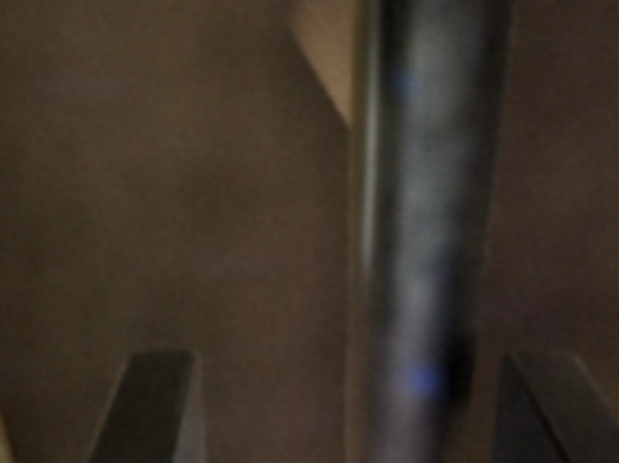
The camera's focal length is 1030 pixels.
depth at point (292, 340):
13 centimeters.
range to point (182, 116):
11 centimeters.
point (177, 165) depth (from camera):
11 centimeters.
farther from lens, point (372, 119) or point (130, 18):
Point (130, 18).
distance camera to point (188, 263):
12 centimeters.
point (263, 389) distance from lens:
13 centimeters.
